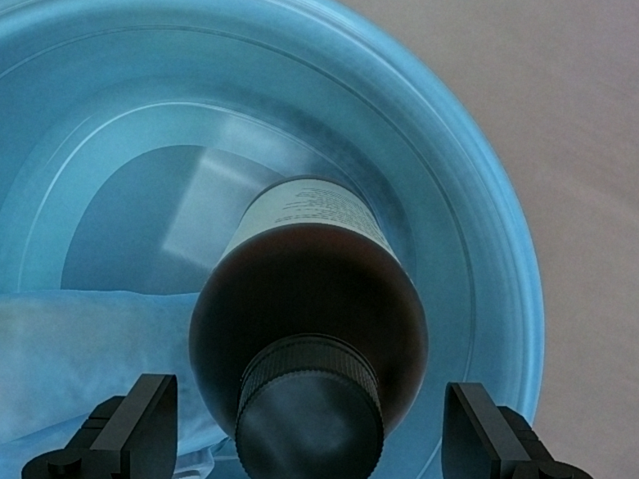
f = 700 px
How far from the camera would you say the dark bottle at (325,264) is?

17 cm

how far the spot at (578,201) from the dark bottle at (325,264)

20 cm

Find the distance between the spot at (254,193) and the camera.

32 cm

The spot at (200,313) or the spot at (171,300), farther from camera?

The spot at (171,300)

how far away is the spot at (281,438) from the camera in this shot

14 cm

